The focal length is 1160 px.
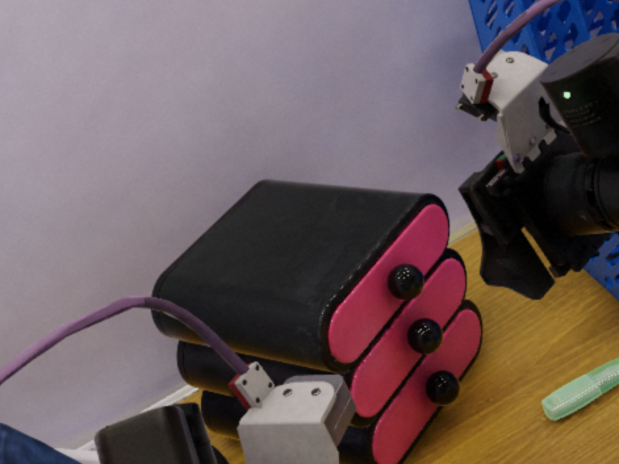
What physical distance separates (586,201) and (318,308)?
24.4cm

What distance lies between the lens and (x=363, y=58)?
1166mm

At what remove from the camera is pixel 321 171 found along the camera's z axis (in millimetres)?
1194

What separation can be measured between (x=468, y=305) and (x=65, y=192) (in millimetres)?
385

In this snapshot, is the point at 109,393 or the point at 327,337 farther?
the point at 109,393

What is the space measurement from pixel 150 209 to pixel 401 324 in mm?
296

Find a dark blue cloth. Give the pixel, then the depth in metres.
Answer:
(30,451), 0.990 metres

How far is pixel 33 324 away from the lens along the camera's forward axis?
44.29 inches

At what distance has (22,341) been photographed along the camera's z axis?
112.7cm

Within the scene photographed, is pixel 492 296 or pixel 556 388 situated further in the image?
pixel 492 296

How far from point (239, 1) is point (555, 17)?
29.6 centimetres

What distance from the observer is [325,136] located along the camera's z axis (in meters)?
1.181

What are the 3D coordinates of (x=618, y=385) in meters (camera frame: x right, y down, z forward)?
(0.265, 0.132, 0.988)

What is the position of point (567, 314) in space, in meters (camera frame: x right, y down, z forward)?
(0.243, 0.078, 1.088)

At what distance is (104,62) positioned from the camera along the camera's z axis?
1058mm

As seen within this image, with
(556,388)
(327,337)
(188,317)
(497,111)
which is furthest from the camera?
(556,388)

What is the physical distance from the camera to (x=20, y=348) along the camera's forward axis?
1129 mm

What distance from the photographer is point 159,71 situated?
3.552ft
